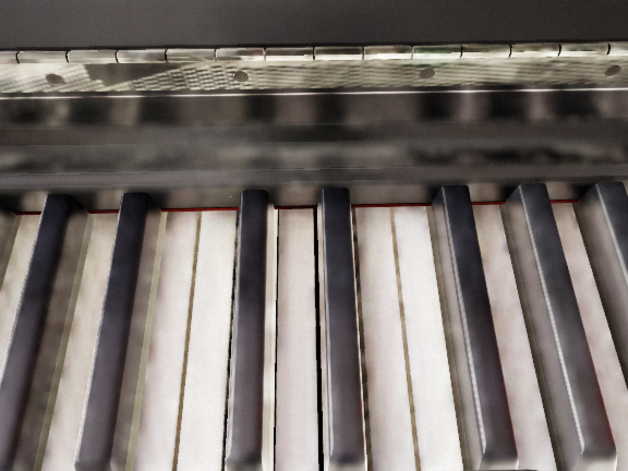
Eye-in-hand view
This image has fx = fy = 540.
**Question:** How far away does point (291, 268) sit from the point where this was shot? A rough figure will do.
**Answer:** ~19 centimeters.

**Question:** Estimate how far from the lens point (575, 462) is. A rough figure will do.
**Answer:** ~15 centimeters.

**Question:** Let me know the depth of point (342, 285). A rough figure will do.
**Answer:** ~17 centimeters.

